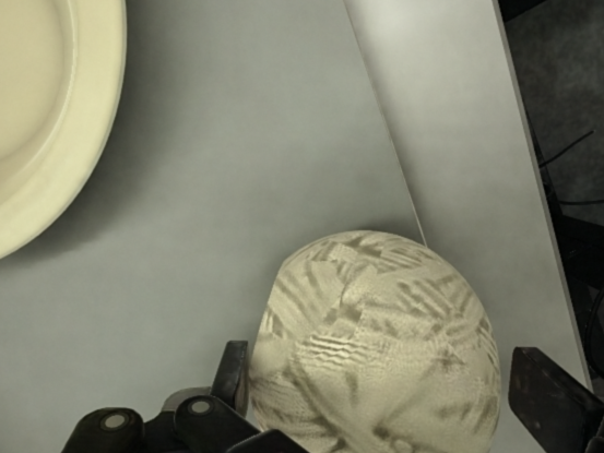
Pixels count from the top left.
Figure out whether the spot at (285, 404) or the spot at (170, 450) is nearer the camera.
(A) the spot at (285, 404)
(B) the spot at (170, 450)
B
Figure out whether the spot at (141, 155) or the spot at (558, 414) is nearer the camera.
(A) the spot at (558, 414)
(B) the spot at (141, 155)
A
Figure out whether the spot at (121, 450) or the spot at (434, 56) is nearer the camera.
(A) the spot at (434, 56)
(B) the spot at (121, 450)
B
